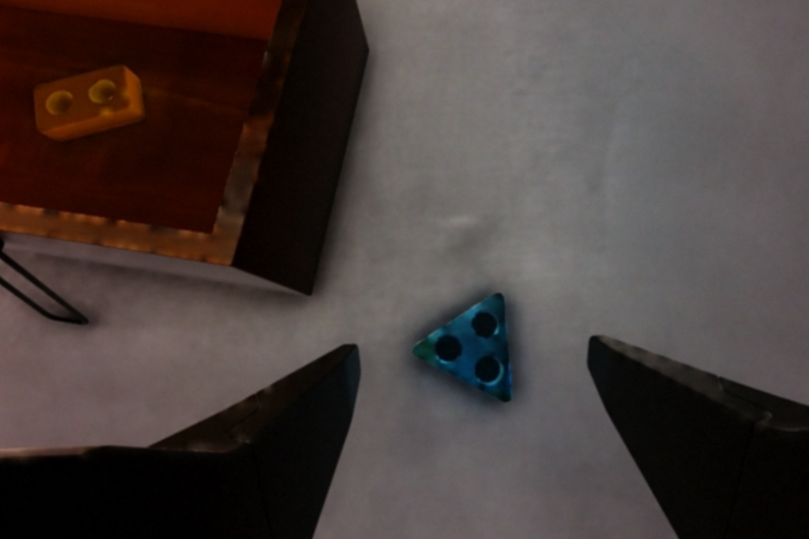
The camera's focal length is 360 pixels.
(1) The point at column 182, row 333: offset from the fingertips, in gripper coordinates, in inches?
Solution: You'd move 5.2 inches left, 0.8 inches down and 2.4 inches forward.
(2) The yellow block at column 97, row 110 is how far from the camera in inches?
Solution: Around 6.9 inches.
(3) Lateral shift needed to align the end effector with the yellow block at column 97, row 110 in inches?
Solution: 6.8 inches left or so.
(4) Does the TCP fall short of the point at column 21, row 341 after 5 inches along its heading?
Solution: no
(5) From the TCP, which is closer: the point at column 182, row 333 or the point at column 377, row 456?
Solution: It's the point at column 377, row 456 that's closer.
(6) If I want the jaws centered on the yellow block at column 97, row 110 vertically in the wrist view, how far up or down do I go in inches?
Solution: It's 3.1 inches up.
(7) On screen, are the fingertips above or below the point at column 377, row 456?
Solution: In the picture, the fingertips are above the point at column 377, row 456.
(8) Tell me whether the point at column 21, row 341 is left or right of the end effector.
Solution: Should be left.
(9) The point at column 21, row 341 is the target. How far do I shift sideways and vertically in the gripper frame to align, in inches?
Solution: Go 8.1 inches left and 1.0 inches down.
